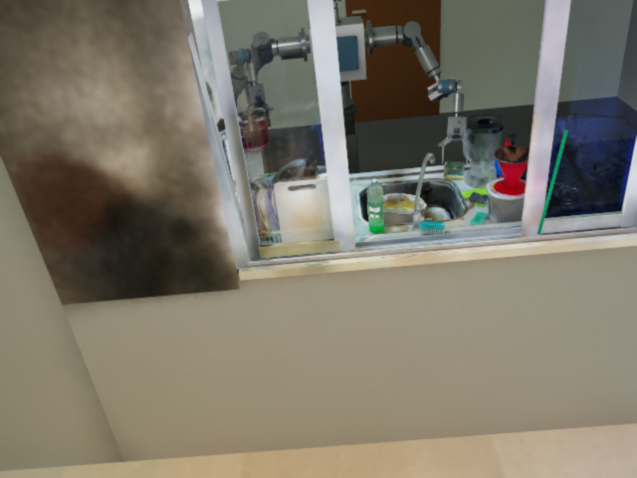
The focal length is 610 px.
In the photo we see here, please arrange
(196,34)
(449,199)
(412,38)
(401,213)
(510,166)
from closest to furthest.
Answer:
(196,34), (510,166), (401,213), (449,199), (412,38)

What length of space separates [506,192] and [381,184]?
617mm

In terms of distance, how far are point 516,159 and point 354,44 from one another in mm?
1153

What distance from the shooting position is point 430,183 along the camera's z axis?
2690mm

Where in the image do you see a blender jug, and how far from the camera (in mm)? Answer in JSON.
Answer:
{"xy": [485, 149], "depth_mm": 2487}

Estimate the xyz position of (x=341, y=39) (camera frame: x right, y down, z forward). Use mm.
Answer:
(115, -983, 2995)

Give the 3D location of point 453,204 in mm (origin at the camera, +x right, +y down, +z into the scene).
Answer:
(584, -149, 2633)

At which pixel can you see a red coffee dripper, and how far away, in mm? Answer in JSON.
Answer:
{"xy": [510, 178], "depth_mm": 2226}

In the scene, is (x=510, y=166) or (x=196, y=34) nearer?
(x=196, y=34)

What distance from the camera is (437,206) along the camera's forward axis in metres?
2.682

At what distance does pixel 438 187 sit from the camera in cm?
269.4

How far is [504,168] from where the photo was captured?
2.205 meters

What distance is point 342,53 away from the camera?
3031mm

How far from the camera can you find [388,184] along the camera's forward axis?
2690 mm

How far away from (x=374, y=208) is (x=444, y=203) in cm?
56.4

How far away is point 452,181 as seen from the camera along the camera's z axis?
2.649 meters

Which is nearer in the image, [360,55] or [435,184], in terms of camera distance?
[435,184]

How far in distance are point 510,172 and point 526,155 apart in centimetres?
8.9

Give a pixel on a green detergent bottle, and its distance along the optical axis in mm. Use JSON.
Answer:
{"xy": [376, 196], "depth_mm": 2250}

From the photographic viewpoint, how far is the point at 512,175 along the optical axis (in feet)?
7.251
